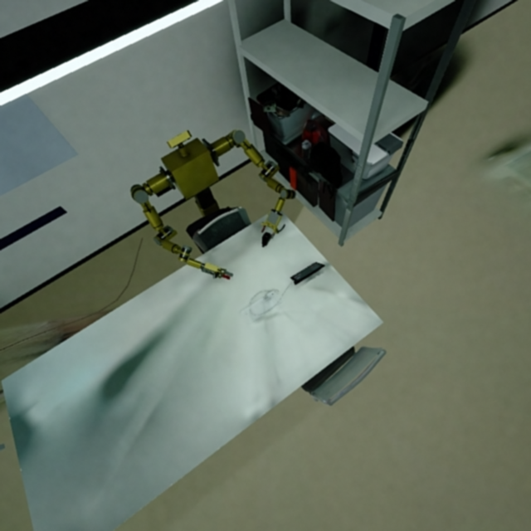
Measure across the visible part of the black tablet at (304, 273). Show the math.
True size ≈ 22.9 cm
Edge pixels: (293, 281), (320, 263)
Size in the image = sqrt((320 - 293)^2 + (281 - 263)^2) = 32 px
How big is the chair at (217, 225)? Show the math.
True size ≈ 47.2 cm
Edge pixels: (193, 241), (245, 209)
Size in the image = sqrt((245 - 193)^2 + (241 - 209)^2) = 61 px
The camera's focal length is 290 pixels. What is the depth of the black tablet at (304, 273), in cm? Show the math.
Distance from the camera = focal length * true size / size in the image = 290 * 22.9 / 32 = 207.5 cm
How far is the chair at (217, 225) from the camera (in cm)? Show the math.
Distance from the camera = focal length * true size / size in the image = 290 * 47.2 / 61 = 224.4 cm
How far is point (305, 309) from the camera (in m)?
2.03
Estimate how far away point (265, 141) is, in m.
3.42
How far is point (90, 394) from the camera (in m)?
1.93
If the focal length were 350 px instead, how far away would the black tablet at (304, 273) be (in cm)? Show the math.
Distance from the camera = focal length * true size / size in the image = 350 * 22.9 / 32 = 250.5 cm
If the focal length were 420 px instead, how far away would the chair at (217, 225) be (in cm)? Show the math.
Distance from the camera = focal length * true size / size in the image = 420 * 47.2 / 61 = 325.0 cm
